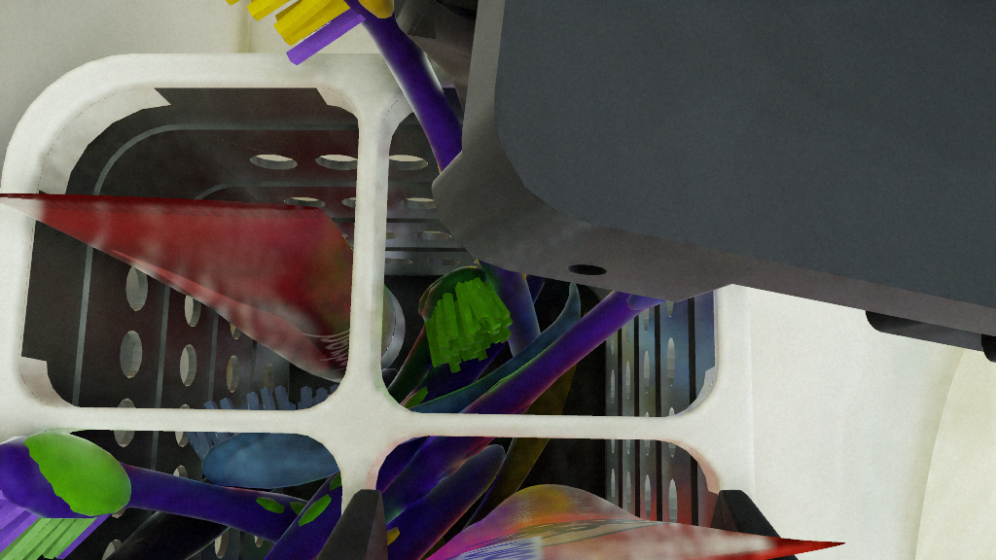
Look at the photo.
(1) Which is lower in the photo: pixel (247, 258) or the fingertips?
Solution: The fingertips.
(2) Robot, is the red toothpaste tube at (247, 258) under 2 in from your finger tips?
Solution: No.
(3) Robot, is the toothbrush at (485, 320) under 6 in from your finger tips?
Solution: Yes.
